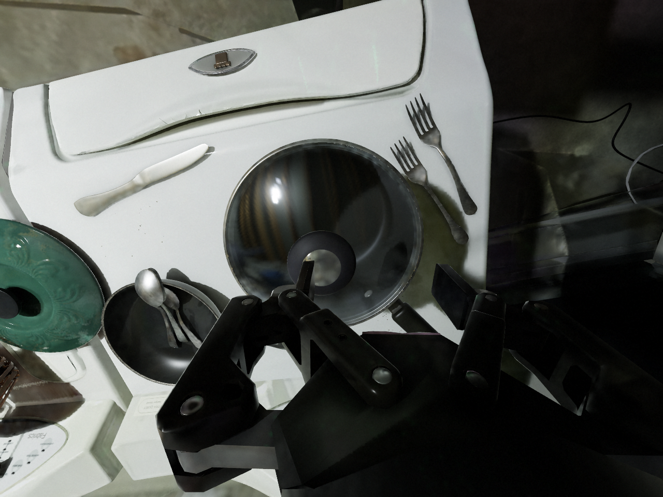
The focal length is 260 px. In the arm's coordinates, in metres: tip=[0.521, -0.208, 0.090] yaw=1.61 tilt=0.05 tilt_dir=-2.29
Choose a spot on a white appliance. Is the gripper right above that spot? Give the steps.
White appliance: at (372, 57)
Going straight down, the gripper lands at: (364, 238)
Error right in the image ≈ 0.015 m
Error up in the image ≈ 0.186 m
Image right, in the arm's axes = (cos(yaw), sin(yaw)) = (cos(1.61), sin(1.61)) = (-0.039, 0.999)
Image up, in the arm's axes = (-sin(yaw), cos(yaw)) = (-0.999, -0.039)
Move = error right * image right + error up * image up = 0.015 * (-0.039, 0.999) + 0.186 * (-0.999, -0.039) = (-0.186, 0.008) m
Goal = tip + move = (0.521, -0.208) + (-0.186, 0.008) = (0.335, -0.200) m
Distance to move = sqrt((-0.186)^2 + 0.008^2) = 0.186 m
Lined up (within 0.02 m)? 0.186 >= 0.02, so no
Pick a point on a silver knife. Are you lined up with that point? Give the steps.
Silver knife: at (188, 159)
Going straight down, the gripper lands at: (364, 238)
Error right in the image ≈ -0.224 m
Error up in the image ≈ 0.058 m
Image right, in the arm's axes = (cos(yaw), sin(yaw)) = (cos(1.61), sin(1.61)) = (-0.039, 0.999)
Image up, in the arm's axes = (-sin(yaw), cos(yaw)) = (-0.999, -0.039)
Move = error right * image right + error up * image up = -0.224 * (-0.039, 0.999) + 0.058 * (-0.999, -0.039) = (-0.049, -0.226) m
Goal = tip + move = (0.521, -0.208) + (-0.049, -0.226) = (0.472, -0.434) m
Distance to move = sqrt((-0.049)^2 + (-0.226)^2) = 0.231 m
Lined up (within 0.02 m)? 0.231 >= 0.02, so no
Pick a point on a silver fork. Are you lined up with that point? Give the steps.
Silver fork: at (414, 176)
Going straight down, the gripper lands at: (364, 238)
Error right in the image ≈ 0.076 m
Error up in the image ≈ 0.041 m
Image right, in the arm's axes = (cos(yaw), sin(yaw)) = (cos(1.61), sin(1.61)) = (-0.039, 0.999)
Image up, in the arm's axes = (-sin(yaw), cos(yaw)) = (-0.999, -0.039)
Move = error right * image right + error up * image up = 0.076 * (-0.039, 0.999) + 0.041 * (-0.999, -0.039) = (-0.044, 0.074) m
Goal = tip + move = (0.521, -0.208) + (-0.044, 0.074) = (0.477, -0.134) m
Distance to move = sqrt((-0.044)^2 + 0.074^2) = 0.086 m
Lined up (within 0.02 m)? 0.086 >= 0.02, so no
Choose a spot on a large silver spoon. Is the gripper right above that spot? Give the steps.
Large silver spoon: at (151, 288)
Going straight down, the gripper lands at: (364, 238)
Error right in the image ≈ -0.289 m
Error up in the image ≈ -0.118 m
Image right, in the arm's axes = (cos(yaw), sin(yaw)) = (cos(1.61), sin(1.61)) = (-0.039, 0.999)
Image up, in the arm's axes = (-sin(yaw), cos(yaw)) = (-0.999, -0.039)
Move = error right * image right + error up * image up = -0.289 * (-0.039, 0.999) + (-0.118) * (-0.999, -0.039) = (0.129, -0.284) m
Goal = tip + move = (0.521, -0.208) + (0.129, -0.284) = (0.650, -0.492) m
Distance to move = sqrt(0.129^2 + (-0.284)^2) = 0.312 m
Lined up (within 0.02 m)? 0.312 >= 0.02, so no
